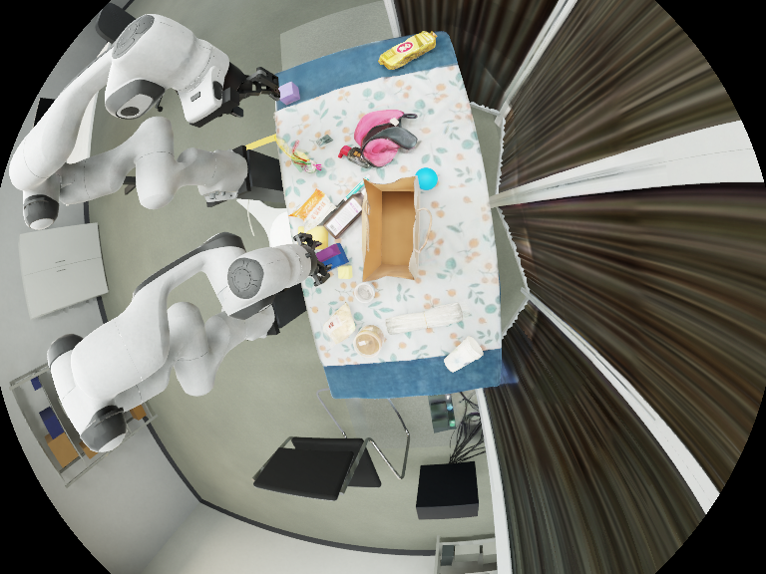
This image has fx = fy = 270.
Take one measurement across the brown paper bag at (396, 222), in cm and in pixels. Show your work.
Real size ≈ 20.7 cm
Opposite edges: (396, 180), (396, 278)
Apparent size = 278 − 180 = 98 px
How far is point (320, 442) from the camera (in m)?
1.308
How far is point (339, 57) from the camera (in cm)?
65.4
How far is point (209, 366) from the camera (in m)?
0.579
